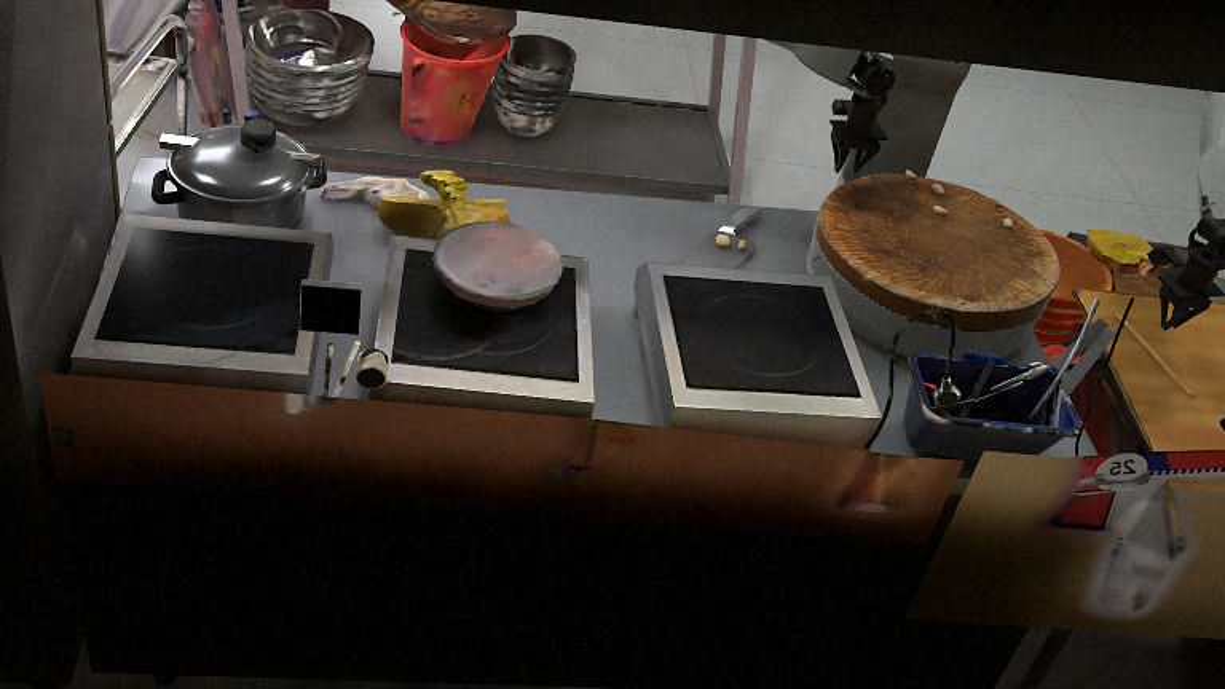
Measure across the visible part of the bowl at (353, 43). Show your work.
Actual span ≈ 37.3 cm
Edges: (247, 40), (374, 40)
Apparent span = 374 - 247 = 127 px
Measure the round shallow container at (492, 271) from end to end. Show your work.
Actual span ≈ 21.8 cm
Edges: (433, 266), (563, 266)
Apparent span = 563 - 433 = 130 px
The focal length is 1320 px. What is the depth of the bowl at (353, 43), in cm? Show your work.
Distance from the camera = focal length * actual span / apparent span = 1320 * 37.3 / 127 = 387.7 cm
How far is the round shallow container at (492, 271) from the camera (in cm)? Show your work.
Distance from the camera = focal length * actual span / apparent span = 1320 * 21.8 / 130 = 221.4 cm
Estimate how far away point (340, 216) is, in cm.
258.5
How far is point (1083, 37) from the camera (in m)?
1.73
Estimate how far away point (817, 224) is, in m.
2.64
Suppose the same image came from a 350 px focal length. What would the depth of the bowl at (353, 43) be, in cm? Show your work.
Distance from the camera = focal length * actual span / apparent span = 350 * 37.3 / 127 = 102.8 cm
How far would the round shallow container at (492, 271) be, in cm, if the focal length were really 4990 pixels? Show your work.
Distance from the camera = focal length * actual span / apparent span = 4990 * 21.8 / 130 = 836.8 cm
